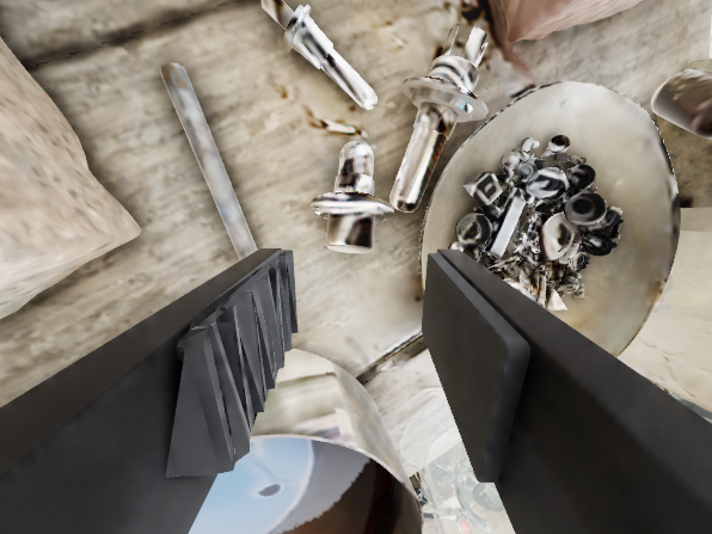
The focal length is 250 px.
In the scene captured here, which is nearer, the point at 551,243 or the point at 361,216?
the point at 361,216

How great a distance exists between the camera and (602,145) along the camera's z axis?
6.31 inches

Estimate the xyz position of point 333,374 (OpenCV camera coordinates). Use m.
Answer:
(-0.012, 0.058, 0.139)

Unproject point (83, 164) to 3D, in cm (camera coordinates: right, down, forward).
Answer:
(-9.9, -3.7, 9.6)

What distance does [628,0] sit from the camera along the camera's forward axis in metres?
0.131

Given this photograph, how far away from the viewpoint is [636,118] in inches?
5.75

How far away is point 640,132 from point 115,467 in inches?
10.15

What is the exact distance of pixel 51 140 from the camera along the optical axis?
8.6cm

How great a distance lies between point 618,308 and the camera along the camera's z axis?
0.633ft

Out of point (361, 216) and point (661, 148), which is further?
point (661, 148)

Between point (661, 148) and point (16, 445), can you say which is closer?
point (16, 445)

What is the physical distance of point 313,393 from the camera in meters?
0.115

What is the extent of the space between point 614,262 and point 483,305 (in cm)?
23.7

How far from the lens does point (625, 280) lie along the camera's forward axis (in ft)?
0.633

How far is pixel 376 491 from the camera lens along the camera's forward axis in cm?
14.5

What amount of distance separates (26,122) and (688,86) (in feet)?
1.003

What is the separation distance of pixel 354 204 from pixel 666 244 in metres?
0.242
